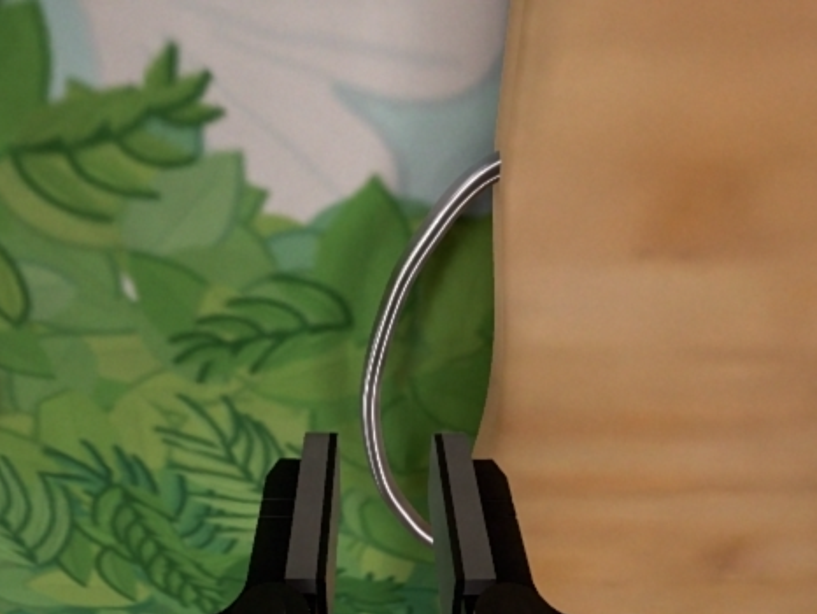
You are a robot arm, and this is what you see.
**Question:** Which way to the surface at <682, 65> from the tool tip, left or right? Tell me briefly.
**Answer:** Right, as far as I can tell.

**Question:** What's nearer the fingertips, the surface at <130, 48> or the surface at <644, 492>? Tell me briefly.
**Answer:** The surface at <644, 492>.

**Question:** How far is the surface at <682, 65> in front of your fingers, counting only the gripper's forward direction? Answer in a sentence.
**Answer:** That'd be 2.0cm.

